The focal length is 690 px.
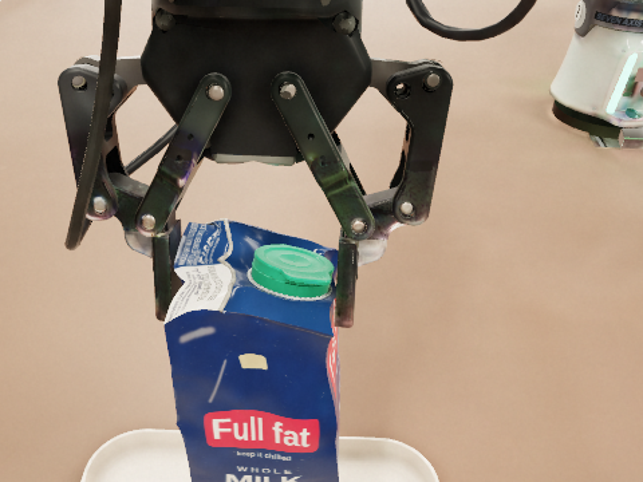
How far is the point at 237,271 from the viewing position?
0.27m

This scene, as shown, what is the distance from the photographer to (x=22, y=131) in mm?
855

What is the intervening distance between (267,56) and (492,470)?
13.25 inches

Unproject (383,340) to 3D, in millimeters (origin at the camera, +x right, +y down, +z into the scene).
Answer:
(50, 81, 565)

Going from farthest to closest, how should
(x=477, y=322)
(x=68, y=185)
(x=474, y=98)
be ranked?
(x=474, y=98)
(x=68, y=185)
(x=477, y=322)

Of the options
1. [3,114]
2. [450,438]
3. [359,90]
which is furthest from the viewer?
[3,114]

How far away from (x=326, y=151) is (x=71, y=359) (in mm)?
364

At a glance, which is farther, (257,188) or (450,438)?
(257,188)

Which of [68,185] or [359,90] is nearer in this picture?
[359,90]

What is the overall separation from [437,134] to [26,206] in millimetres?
578

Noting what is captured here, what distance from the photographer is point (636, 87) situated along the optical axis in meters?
0.87

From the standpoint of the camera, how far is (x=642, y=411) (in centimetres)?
51.5

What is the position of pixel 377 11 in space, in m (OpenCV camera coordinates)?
(0.107, -0.446, 1.351)

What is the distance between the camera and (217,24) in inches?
9.43

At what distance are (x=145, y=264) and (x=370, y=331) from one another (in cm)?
21.9

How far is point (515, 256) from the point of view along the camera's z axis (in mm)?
674

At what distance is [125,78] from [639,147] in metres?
0.79

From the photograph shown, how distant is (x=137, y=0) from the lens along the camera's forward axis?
4.465 feet

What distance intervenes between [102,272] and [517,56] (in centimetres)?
81.7

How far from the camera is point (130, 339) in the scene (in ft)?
1.81

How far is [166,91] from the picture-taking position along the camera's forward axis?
0.25 meters

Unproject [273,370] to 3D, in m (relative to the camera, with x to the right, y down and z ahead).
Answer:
(-0.018, 0.049, 0.263)

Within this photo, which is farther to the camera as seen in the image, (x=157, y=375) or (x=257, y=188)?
(x=257, y=188)
